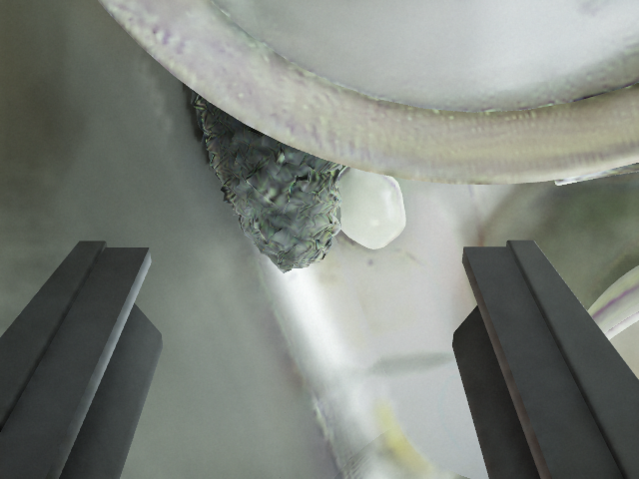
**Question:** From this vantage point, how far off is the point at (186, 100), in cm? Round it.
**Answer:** It's about 20cm away.

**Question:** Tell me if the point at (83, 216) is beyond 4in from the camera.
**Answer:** Yes.

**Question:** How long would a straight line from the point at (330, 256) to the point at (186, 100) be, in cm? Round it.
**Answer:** Roughly 7cm in a straight line.

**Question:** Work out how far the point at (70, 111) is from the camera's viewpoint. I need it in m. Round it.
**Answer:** Looks like 0.17m.

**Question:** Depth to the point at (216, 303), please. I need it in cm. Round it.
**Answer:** Looks like 21cm.

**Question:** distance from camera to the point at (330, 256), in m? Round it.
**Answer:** 0.23m, roughly.

